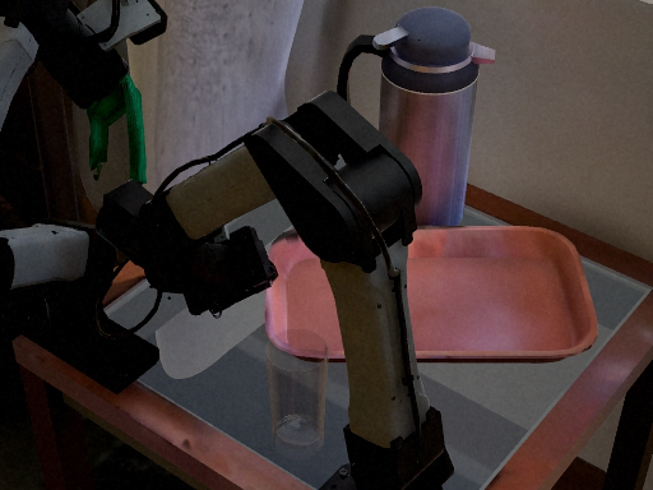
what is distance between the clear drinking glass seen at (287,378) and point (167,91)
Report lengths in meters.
0.47 metres

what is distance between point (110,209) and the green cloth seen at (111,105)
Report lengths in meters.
0.20 metres

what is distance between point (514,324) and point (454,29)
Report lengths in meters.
0.36 metres

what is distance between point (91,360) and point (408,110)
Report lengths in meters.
0.48 metres

